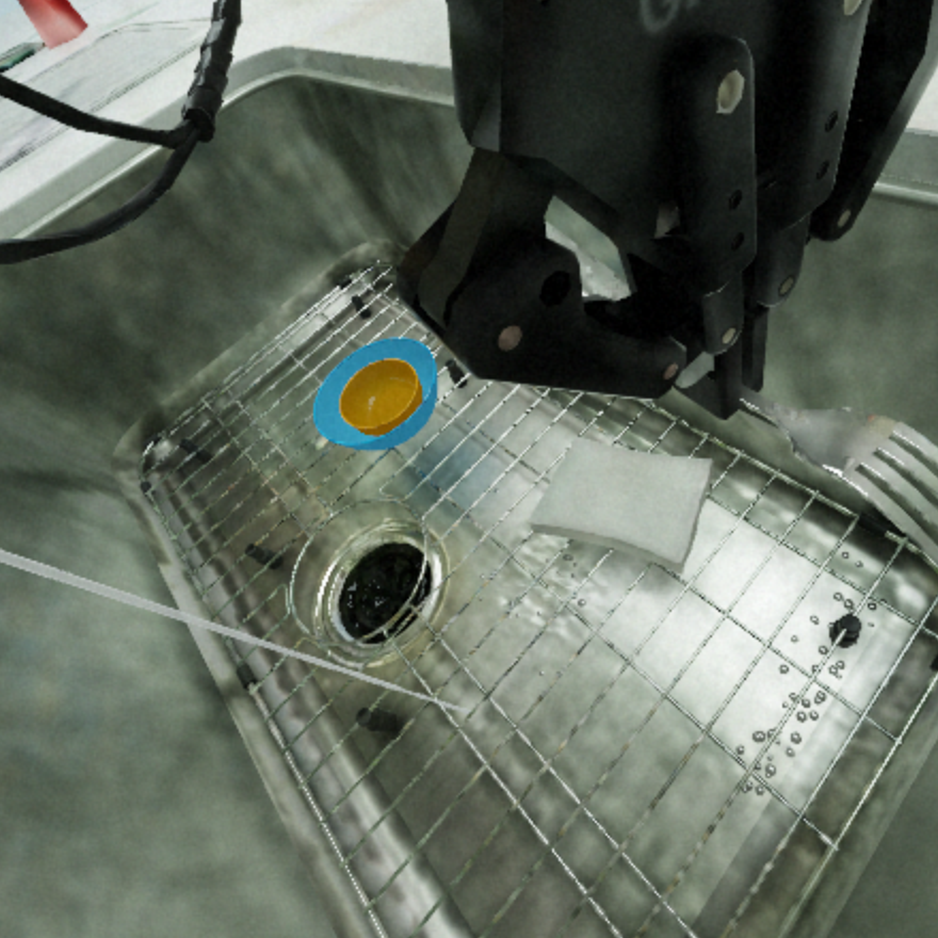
**Which has the larger distance to the camera, the white sponge or the fork located at <862, 438>? Tell me briefly.**
The white sponge.

**teleop here, will the white sponge fit between the pads at 3 cm open?**
No

**Need to know how long the white sponge is before moving on. Tell me briefly.**
10.5 cm or so.

